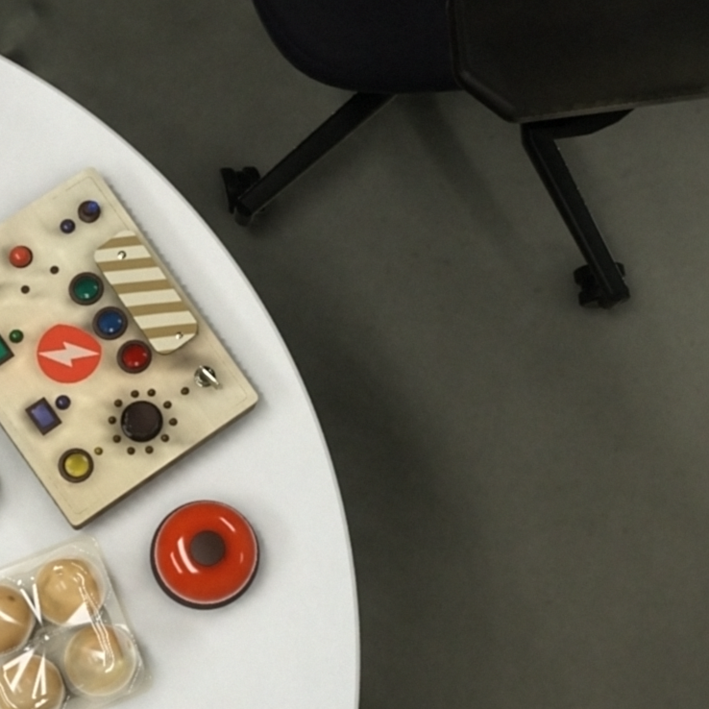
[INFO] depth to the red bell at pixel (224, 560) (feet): 4
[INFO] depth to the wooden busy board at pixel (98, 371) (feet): 4
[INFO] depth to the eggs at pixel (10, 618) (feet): 3
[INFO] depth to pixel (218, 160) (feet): 6
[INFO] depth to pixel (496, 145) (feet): 7
